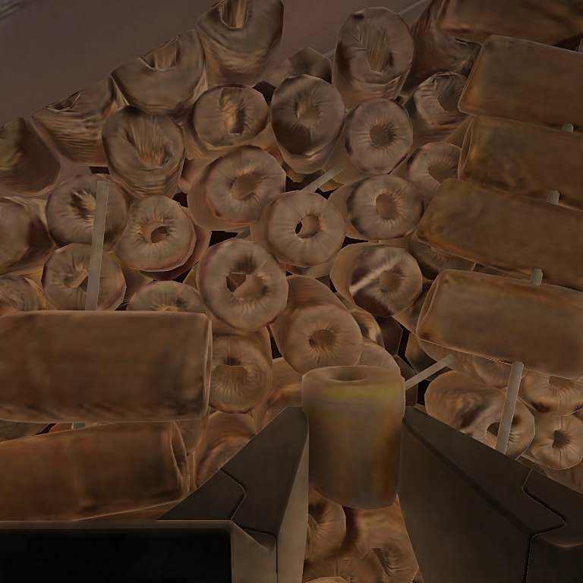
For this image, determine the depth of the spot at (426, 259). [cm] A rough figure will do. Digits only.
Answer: 15
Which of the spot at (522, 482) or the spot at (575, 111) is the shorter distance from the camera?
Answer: spot at (522, 482)
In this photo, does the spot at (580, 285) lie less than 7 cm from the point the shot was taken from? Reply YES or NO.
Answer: NO.
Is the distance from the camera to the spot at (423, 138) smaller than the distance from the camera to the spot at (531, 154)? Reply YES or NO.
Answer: NO.
